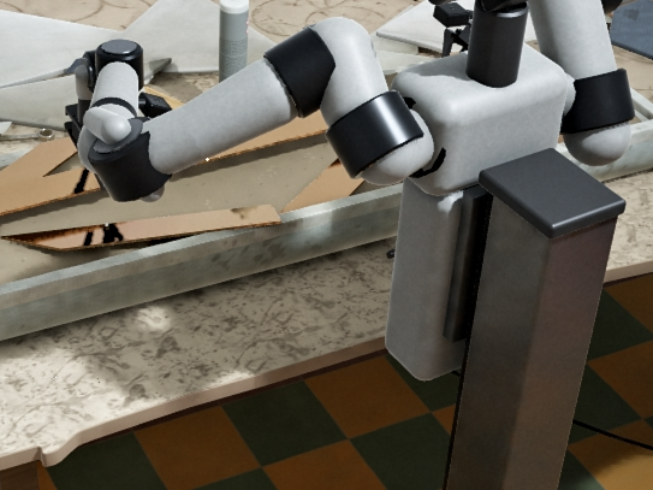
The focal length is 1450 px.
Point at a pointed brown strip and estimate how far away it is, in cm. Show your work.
Pixel: (213, 220)
Opposite edges: (27, 244), (276, 213)
Size in the image = √((276 − 27)² + (244 − 213)²) = 251 px
Actual size ≈ 35.5 cm
Distance = focal length × actual size ÷ size in the image = 1450 × 35.5 ÷ 251 = 205.1 cm
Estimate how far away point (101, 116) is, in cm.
166.4
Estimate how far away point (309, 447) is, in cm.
299.6
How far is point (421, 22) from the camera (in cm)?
265.4
